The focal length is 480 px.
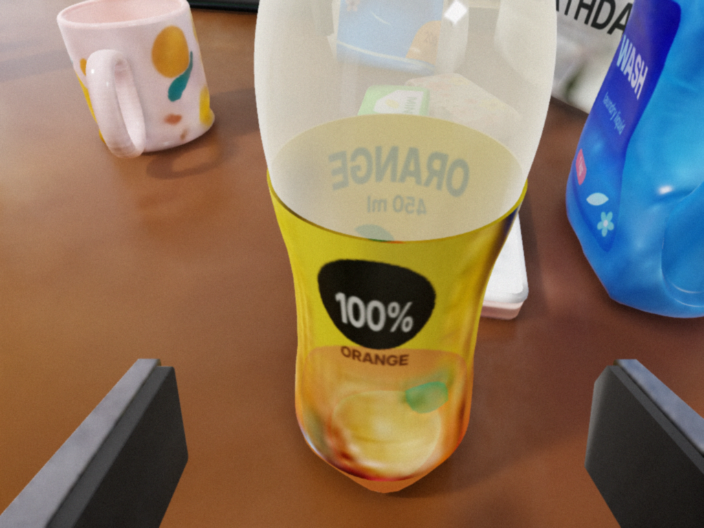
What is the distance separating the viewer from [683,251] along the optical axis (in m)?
0.217

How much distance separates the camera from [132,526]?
0.073 metres

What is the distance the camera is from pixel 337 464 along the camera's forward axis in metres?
0.165

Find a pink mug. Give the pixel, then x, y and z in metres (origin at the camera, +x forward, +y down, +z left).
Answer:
(144,91), at (0.353, -0.128, 0.154)

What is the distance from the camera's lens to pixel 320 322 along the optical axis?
0.131 metres

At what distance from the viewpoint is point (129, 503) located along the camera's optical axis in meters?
0.072

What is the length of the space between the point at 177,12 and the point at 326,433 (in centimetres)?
32.7

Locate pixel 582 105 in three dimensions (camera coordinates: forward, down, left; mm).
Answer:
(412, -137, -199)

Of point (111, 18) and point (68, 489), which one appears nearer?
point (68, 489)

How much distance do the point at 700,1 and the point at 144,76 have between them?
0.332m

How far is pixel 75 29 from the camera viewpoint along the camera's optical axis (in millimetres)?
326

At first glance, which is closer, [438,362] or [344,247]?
[344,247]

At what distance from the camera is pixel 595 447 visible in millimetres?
92

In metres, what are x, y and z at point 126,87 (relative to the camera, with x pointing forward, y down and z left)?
(0.342, -0.126, 0.162)

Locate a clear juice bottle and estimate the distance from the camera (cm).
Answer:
(409, 216), 9.4 cm

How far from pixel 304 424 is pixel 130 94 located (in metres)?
0.289

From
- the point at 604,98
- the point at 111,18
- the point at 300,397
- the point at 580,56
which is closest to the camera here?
the point at 300,397

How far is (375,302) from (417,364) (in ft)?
0.092

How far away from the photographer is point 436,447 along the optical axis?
159mm
